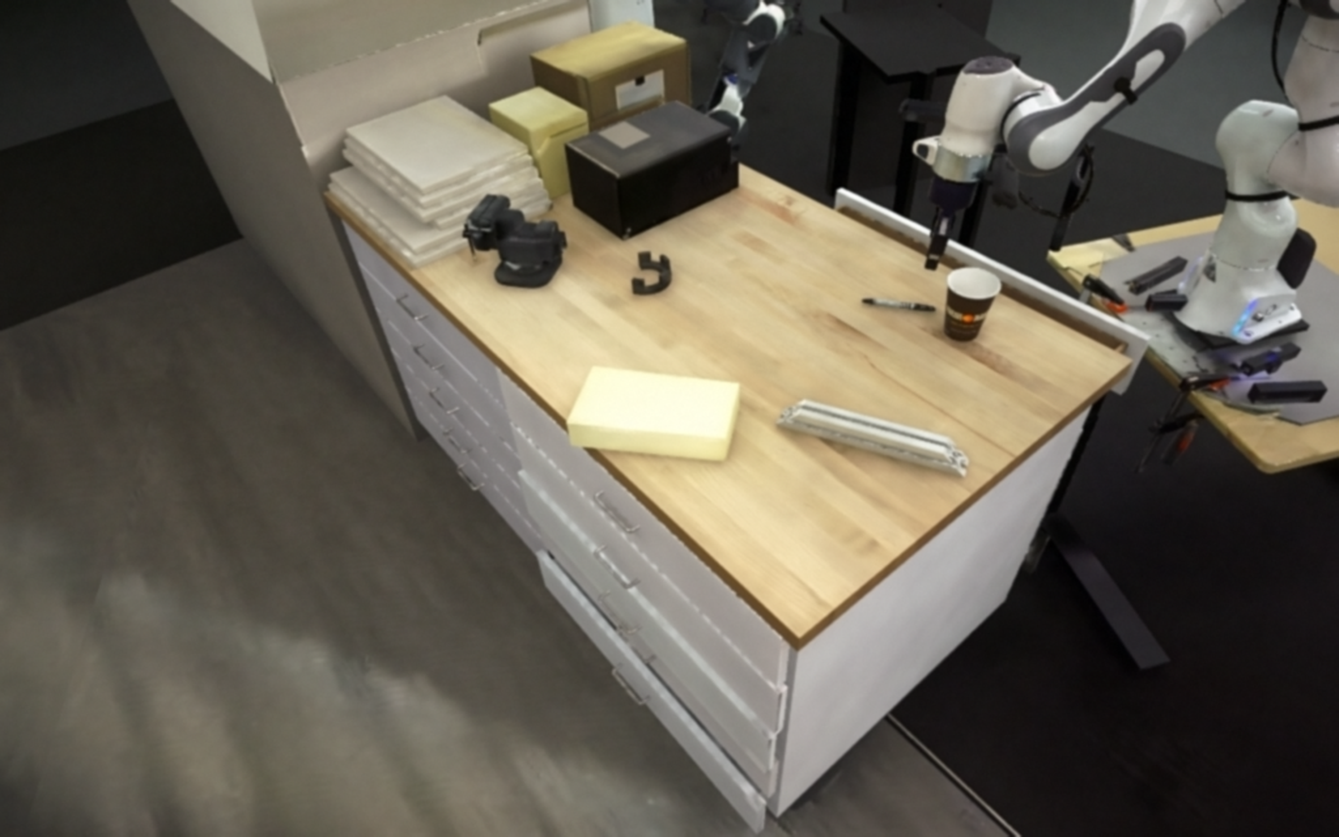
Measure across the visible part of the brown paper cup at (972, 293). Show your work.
Real span ~ 12.8 cm
Endpoints: (969, 341), (974, 268)
Span in pixels = sqrt((974 - 969)**2 + (341 - 268)**2) = 73 px
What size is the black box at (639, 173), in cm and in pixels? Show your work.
Real span ~ 37.4 cm
Endpoints: (573, 200), (730, 138)
Span in pixels = sqrt((730 - 573)**2 + (200 - 138)**2) = 169 px
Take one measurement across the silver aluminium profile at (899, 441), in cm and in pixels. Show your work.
Real span ~ 29.6 cm
Endpoints: (783, 409), (968, 460)
Span in pixels = sqrt((968 - 783)**2 + (460 - 409)**2) = 192 px
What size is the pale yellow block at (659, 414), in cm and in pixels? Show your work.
Real span ~ 26.1 cm
Endpoints: (574, 404), (734, 424)
Span in pixels = sqrt((734 - 574)**2 + (424 - 404)**2) = 161 px
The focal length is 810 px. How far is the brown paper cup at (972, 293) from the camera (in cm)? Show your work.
Distance from the camera = focal length * real span / span in pixels = 810 * 12.8 / 73 = 142.0 cm
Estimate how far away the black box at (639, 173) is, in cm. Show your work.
Distance from the camera = focal length * real span / span in pixels = 810 * 37.4 / 169 = 179.3 cm
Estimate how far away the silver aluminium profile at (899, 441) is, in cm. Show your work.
Distance from the camera = focal length * real span / span in pixels = 810 * 29.6 / 192 = 124.9 cm
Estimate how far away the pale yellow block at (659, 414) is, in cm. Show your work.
Distance from the camera = focal length * real span / span in pixels = 810 * 26.1 / 161 = 131.3 cm
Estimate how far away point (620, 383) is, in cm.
133.4
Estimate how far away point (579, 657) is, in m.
2.007
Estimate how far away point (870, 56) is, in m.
2.695
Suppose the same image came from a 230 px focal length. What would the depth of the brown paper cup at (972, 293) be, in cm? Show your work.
Distance from the camera = focal length * real span / span in pixels = 230 * 12.8 / 73 = 40.3 cm
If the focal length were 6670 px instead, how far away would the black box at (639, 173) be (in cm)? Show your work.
Distance from the camera = focal length * real span / span in pixels = 6670 * 37.4 / 169 = 1476.1 cm
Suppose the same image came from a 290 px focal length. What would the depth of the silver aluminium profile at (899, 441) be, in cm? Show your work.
Distance from the camera = focal length * real span / span in pixels = 290 * 29.6 / 192 = 44.7 cm
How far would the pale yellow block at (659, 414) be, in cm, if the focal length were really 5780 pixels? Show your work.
Distance from the camera = focal length * real span / span in pixels = 5780 * 26.1 / 161 = 937.0 cm
